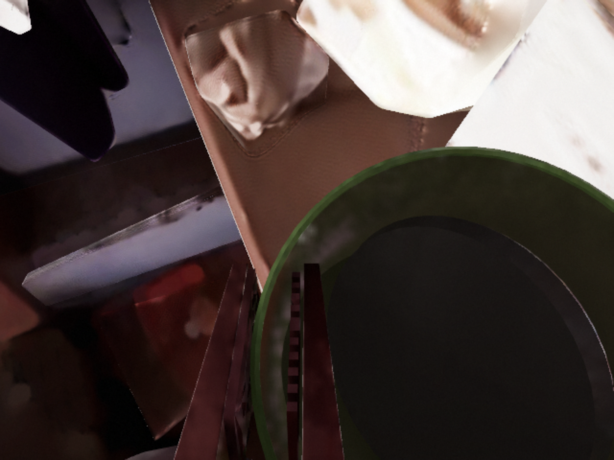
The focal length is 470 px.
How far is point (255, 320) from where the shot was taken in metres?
0.104

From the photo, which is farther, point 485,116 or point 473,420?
point 485,116

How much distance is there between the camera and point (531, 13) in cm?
20.4

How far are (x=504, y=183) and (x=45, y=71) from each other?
51.8 cm

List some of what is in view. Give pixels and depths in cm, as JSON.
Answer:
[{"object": "crumpled paper", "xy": [270, 54], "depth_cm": 27.5}]

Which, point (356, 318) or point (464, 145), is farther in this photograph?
point (464, 145)

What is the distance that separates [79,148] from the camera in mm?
549

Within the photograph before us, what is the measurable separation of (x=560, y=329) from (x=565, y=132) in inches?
3.18

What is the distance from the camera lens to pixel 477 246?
12.3 cm

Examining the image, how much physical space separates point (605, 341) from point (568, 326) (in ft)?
0.133

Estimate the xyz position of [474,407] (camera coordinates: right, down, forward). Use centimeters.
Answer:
(4.7, 5.0, 13.1)

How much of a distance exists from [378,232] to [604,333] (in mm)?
73

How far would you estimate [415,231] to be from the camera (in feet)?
0.449

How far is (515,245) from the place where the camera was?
0.396 ft

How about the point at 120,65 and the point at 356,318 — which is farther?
the point at 120,65

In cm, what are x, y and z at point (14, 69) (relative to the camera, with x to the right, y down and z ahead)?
(-29.5, -16.3, 47.2)

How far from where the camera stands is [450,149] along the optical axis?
0.118 metres

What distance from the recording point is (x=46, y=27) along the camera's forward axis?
1.422 ft
